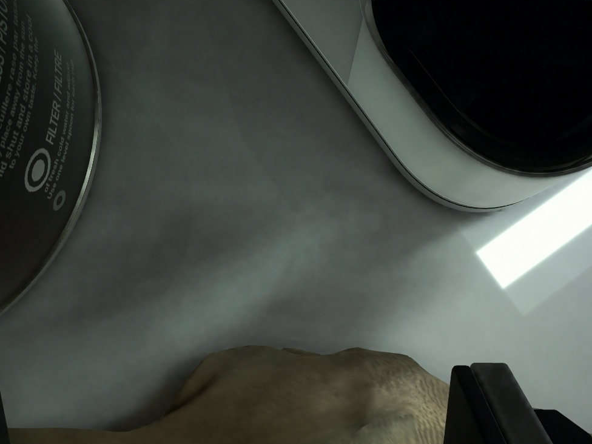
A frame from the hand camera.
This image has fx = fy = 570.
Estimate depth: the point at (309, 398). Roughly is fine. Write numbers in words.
Thirteen centimetres.
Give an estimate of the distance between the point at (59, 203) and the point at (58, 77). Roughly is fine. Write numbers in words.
Four centimetres.
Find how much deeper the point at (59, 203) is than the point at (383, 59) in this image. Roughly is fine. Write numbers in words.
Three centimetres.
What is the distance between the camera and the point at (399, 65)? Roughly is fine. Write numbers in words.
Fourteen centimetres.
